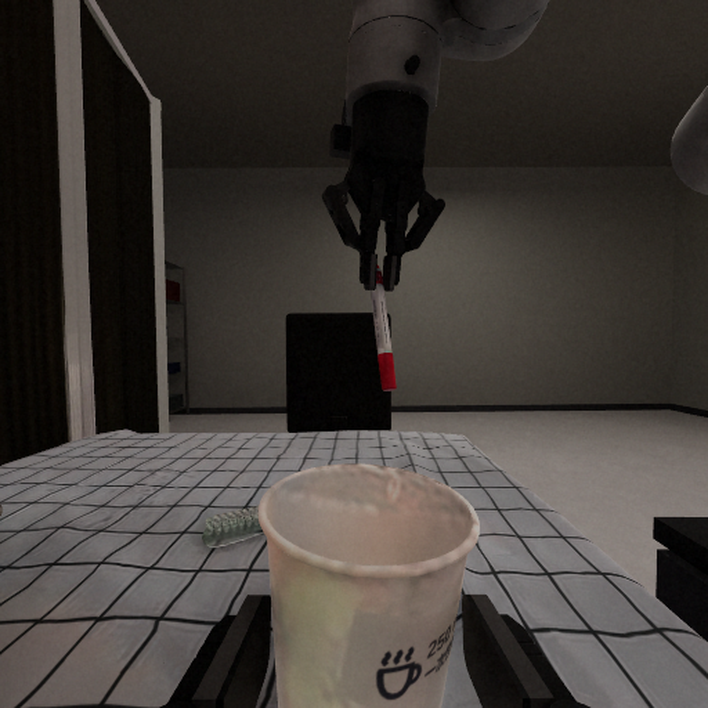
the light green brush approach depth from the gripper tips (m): 0.183
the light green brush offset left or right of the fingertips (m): left by 0.119
